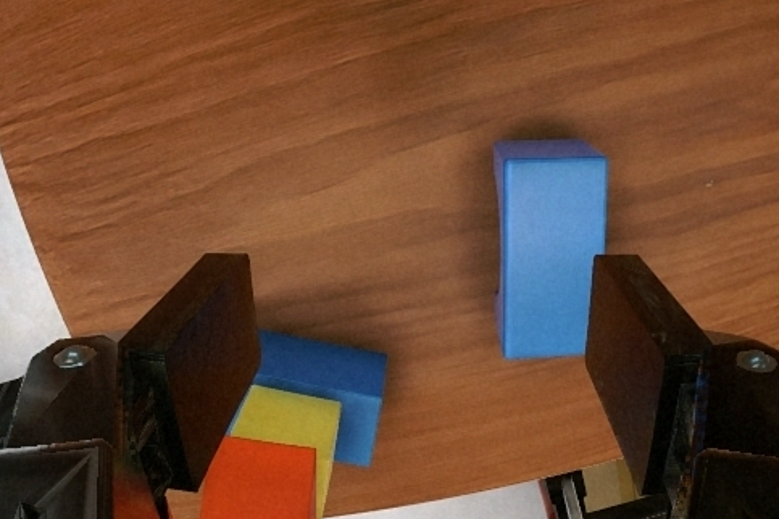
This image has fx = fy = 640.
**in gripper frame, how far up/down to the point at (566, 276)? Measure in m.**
Down by 0.021 m

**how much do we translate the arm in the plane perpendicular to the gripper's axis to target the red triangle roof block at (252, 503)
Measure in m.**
Left by 0.045 m, down by 0.069 m

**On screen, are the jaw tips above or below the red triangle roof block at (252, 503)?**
Above

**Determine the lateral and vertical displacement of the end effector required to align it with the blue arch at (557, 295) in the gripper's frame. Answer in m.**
Right by 0.037 m, down by 0.027 m

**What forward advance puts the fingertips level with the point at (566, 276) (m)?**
~0.062 m

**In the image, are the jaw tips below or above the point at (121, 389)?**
Above

